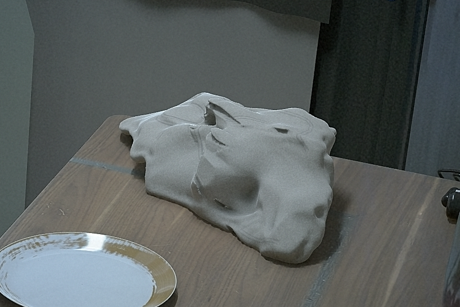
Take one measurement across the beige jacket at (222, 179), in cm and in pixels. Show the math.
True size ≈ 19.8 cm
Endpoints: (215, 224), (235, 102)
Size in the image = √((235 − 215)² + (224 − 102)²) = 124 px
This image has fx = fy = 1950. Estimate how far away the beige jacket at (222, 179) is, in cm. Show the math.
Distance = focal length × true size ÷ size in the image = 1950 × 19.8 ÷ 124 = 311.4 cm
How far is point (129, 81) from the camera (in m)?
4.512
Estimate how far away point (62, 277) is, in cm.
274.5
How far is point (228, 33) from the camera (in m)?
4.405
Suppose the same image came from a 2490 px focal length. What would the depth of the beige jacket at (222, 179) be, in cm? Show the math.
Distance = focal length × true size ÷ size in the image = 2490 × 19.8 ÷ 124 = 397.6 cm
